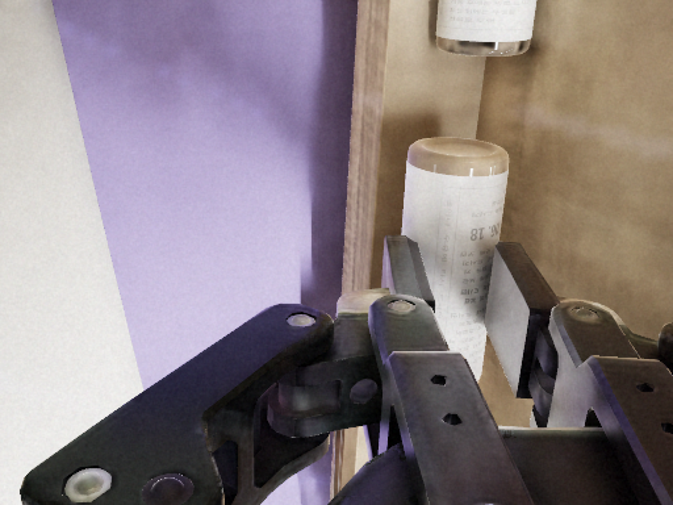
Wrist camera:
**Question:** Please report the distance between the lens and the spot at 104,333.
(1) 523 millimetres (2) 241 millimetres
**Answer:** 2

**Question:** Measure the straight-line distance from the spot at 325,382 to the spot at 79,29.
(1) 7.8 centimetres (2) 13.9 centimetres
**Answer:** 2

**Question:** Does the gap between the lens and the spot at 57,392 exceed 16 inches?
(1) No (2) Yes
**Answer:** 1

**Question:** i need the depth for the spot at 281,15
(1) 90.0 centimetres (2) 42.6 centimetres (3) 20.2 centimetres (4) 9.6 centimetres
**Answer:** 3

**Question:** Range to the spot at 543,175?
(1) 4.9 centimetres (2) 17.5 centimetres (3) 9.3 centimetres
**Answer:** 2

